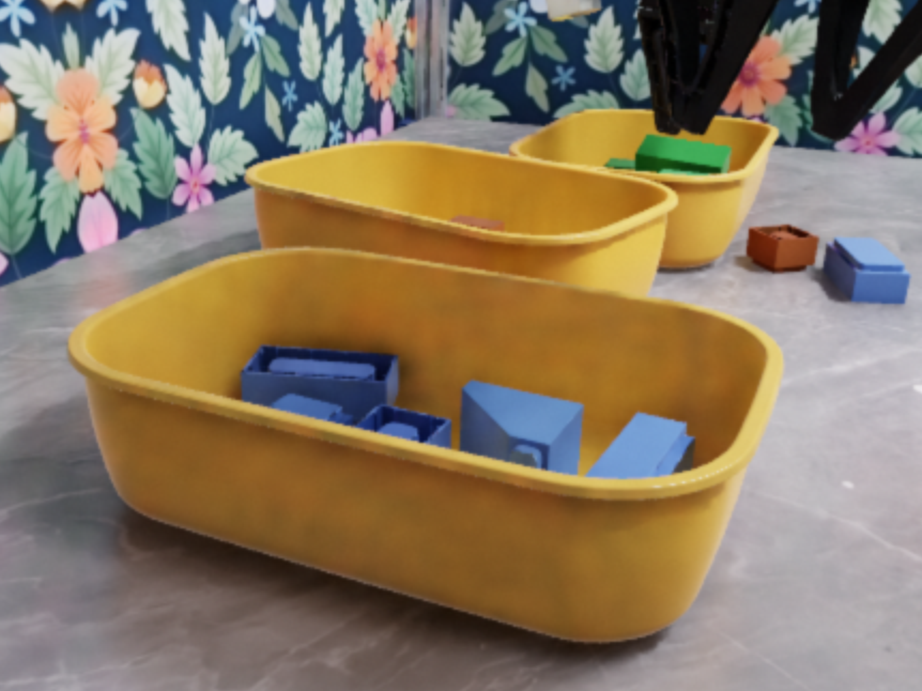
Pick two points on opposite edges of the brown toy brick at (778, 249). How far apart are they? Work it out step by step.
Physical size ≈ 4.4 cm
Opposite edges: (746, 249), (817, 249)
Size in pixels = 817 - 746 = 71 px
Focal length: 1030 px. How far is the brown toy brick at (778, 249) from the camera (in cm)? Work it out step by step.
Depth = focal length · physical size / size in pixels = 1030 · 4.4 / 71 = 63.8 cm
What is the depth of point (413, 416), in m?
0.411
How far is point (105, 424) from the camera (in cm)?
35.6
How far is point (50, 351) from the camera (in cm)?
52.8
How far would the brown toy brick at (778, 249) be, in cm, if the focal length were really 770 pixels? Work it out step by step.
Depth = focal length · physical size / size in pixels = 770 · 4.4 / 71 = 47.7 cm
